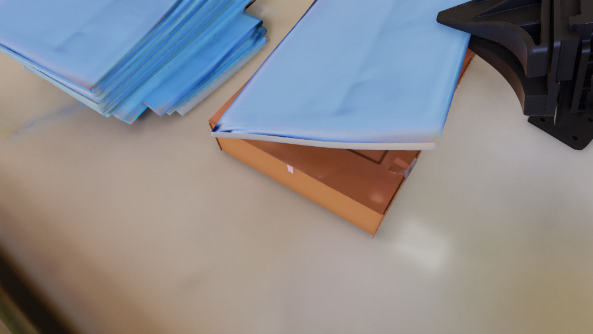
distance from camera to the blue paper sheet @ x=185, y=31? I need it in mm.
458 millimetres
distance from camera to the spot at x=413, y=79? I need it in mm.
262 millimetres
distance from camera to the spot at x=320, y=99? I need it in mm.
297 millimetres
